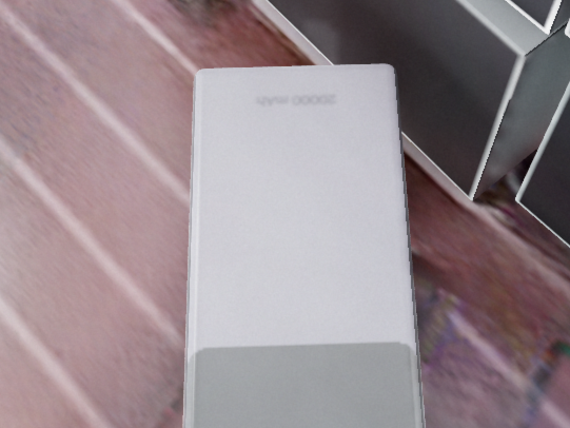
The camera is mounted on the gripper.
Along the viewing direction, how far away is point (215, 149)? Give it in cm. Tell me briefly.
Depth: 21.1 cm.

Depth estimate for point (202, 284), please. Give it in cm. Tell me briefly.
Approximately 19.6 cm.

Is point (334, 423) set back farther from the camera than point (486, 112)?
No.

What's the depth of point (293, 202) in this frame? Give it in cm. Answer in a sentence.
It's roughly 20.4 cm from the lens.

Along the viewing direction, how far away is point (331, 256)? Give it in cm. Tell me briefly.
Approximately 19.8 cm.

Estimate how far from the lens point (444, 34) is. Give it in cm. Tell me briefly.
Maybe 21.2 cm.

